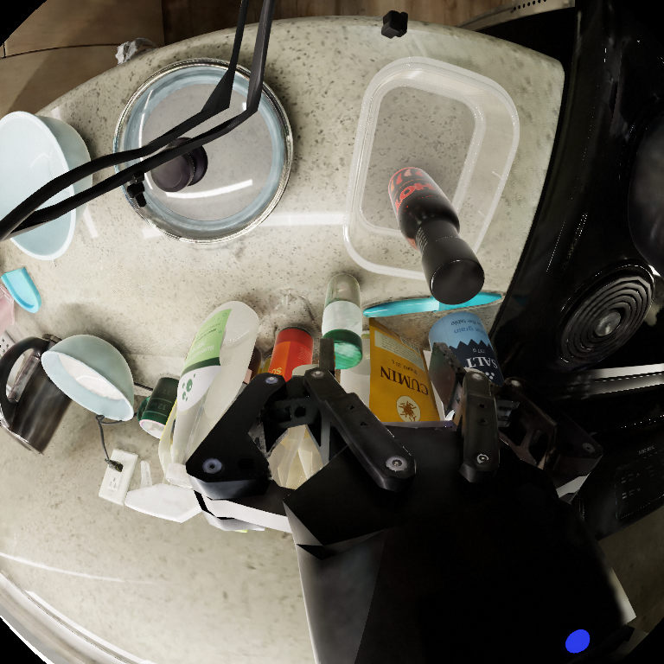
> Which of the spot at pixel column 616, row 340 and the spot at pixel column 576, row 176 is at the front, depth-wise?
Closer: the spot at pixel column 576, row 176
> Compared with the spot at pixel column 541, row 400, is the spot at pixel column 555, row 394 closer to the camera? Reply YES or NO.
NO
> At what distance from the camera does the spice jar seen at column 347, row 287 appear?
Its depth is about 328 mm.
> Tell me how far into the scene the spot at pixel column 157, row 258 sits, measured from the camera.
Roughly 342 mm from the viewpoint.
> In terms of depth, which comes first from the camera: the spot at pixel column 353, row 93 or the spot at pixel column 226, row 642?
I'd say the spot at pixel column 353, row 93.
